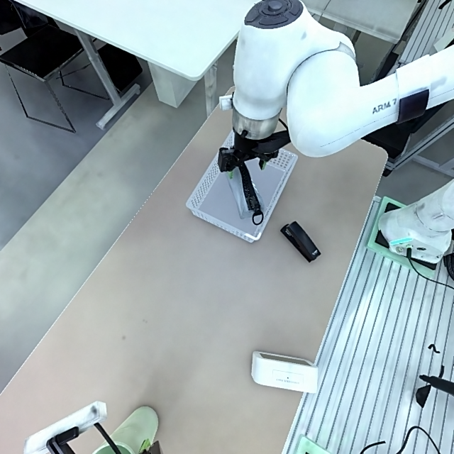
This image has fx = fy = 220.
I'd like the real length of the black stapler at (303, 247), please. I need it in mm.
about 117mm

Does the white block at (269, 370) fit in 120mm of space side to side?
yes

Check the length of the white block at (269, 370). I need it in mm.
about 139mm

